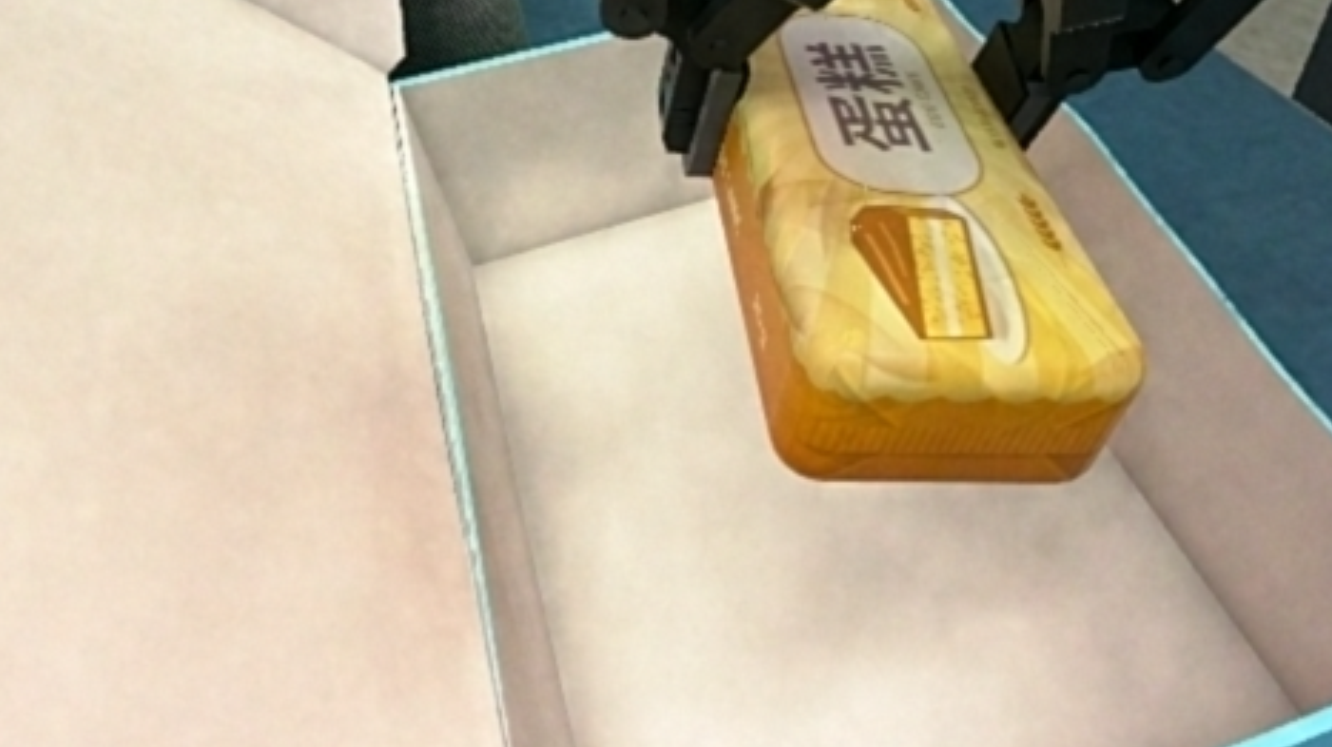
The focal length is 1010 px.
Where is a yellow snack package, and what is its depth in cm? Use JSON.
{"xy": [974, 335], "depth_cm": 16.2}
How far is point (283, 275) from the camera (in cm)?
24.9
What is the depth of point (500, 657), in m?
0.216
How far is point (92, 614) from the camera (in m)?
0.158
